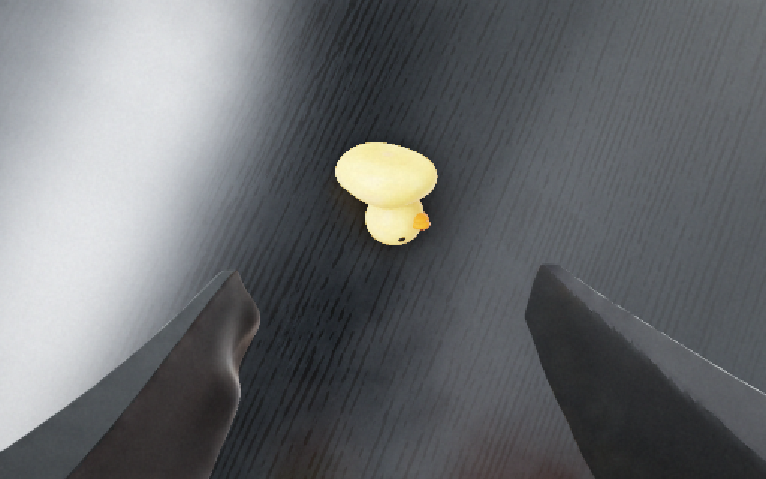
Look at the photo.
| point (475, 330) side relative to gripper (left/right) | right |
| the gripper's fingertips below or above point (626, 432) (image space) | above |
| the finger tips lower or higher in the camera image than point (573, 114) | lower |
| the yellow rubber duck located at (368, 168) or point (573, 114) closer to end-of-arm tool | the yellow rubber duck located at (368, 168) |
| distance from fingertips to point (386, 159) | 0.075 m |
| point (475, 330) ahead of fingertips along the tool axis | 0.051 m |
